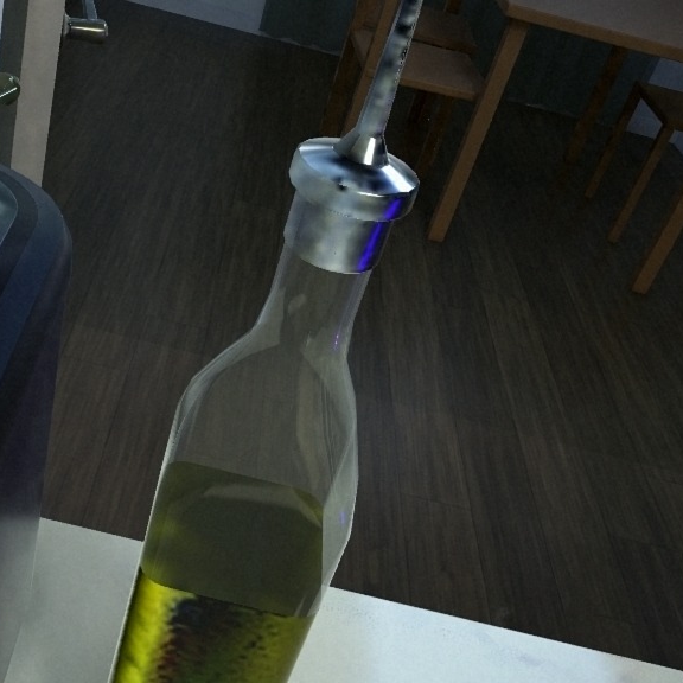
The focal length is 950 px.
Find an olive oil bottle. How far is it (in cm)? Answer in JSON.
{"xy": [243, 420], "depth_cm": 25.7}
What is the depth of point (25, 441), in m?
0.301
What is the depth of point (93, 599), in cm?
43.3
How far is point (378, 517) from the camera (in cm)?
190.3
